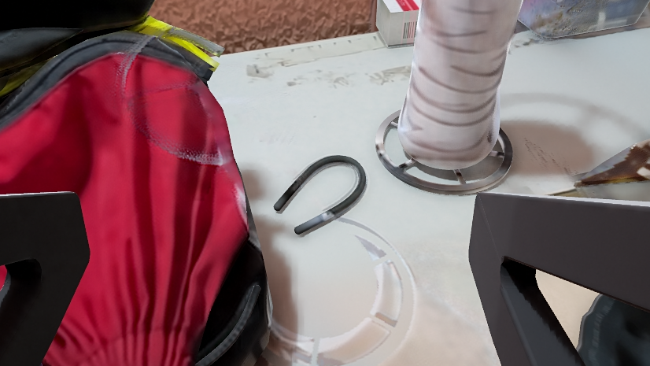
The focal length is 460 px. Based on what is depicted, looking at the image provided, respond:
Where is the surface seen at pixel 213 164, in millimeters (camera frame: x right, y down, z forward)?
(-44, -7, 177)

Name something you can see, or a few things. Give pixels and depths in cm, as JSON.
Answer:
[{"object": "clear plastic tub", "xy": [539, 13], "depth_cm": 38.4}]

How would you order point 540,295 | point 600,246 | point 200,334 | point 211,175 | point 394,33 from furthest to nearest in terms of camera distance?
point 394,33 → point 211,175 → point 200,334 → point 540,295 → point 600,246

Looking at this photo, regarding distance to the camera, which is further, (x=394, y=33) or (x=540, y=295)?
(x=394, y=33)

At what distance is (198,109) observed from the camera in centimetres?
17.7

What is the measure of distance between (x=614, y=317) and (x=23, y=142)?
0.249 meters

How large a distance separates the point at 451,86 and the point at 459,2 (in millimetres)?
44

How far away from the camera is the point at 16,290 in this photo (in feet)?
0.236

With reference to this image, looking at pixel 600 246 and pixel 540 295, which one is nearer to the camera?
pixel 600 246

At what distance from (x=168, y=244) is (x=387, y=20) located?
0.953 ft

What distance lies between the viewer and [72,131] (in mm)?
172

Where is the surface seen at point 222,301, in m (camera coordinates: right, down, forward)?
(-0.039, 0.045, 0.174)

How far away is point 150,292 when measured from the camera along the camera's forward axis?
0.493 ft

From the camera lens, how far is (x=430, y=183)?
26.6cm

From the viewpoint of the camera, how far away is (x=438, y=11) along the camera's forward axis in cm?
21.5

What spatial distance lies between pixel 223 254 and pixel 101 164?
5.9 cm

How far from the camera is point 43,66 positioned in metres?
0.168

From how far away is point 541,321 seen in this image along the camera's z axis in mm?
69
